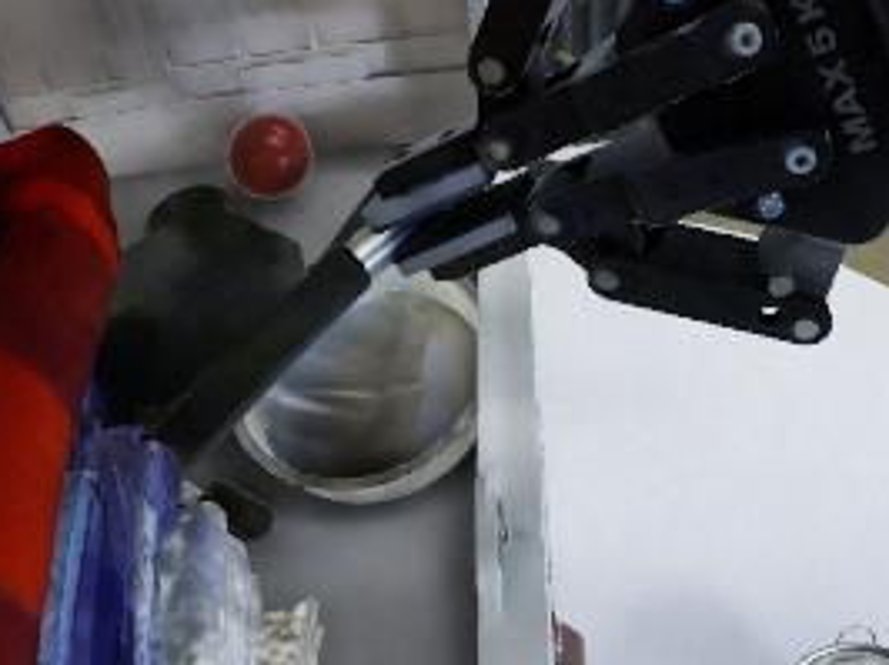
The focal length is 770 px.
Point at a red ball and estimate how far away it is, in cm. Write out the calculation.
Position in the image: (282, 162)
Edges: (269, 114), (269, 196)
Size in pixels = 196 - 114 = 82 px
True size ≈ 3.6 cm
Depth = focal length · true size / size in pixels = 770 · 3.6 / 82 = 33.8 cm
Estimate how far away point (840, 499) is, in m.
0.513
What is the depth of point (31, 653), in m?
0.092
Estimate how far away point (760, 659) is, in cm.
44.2
